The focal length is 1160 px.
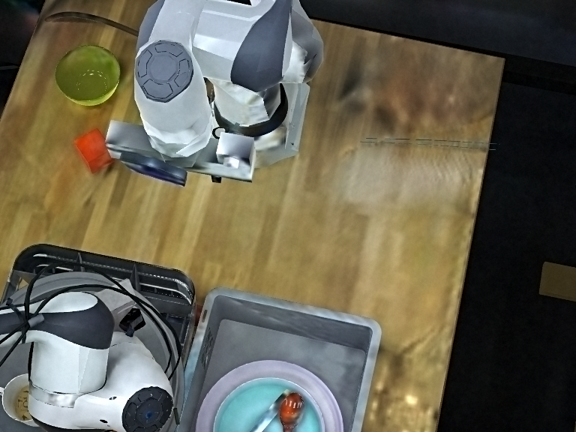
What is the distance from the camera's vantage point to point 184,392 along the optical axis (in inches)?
72.06

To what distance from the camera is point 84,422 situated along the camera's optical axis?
146.0cm

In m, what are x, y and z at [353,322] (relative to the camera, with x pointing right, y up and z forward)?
(0.107, -0.175, 1.899)

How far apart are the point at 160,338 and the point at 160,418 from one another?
400 millimetres

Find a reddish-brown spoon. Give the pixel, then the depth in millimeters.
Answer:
(292,415), 1941 millimeters

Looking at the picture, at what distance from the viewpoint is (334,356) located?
1.995 m

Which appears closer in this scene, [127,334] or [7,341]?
[7,341]

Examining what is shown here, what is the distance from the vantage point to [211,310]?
1920 millimetres

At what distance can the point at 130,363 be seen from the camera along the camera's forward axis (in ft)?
4.932

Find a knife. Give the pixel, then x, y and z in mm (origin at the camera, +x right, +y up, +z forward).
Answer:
[272, 408], at (-26, -322, 1946)

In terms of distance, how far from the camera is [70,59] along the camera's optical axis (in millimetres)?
2198

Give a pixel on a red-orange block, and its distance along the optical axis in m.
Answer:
(95, 150), 2.108 m

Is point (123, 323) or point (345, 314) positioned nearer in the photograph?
point (123, 323)

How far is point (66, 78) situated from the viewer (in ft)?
7.226

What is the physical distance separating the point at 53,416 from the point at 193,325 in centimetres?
51.8

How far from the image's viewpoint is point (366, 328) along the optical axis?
75.13 inches

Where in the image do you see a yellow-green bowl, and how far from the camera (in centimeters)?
(79,68), 221.9 centimeters

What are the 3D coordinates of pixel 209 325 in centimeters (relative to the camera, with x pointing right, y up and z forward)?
(-13.0, -18.1, 192.6)

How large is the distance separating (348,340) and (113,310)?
1.710ft

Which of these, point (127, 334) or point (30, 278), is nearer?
point (127, 334)

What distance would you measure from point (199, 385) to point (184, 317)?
0.393 ft
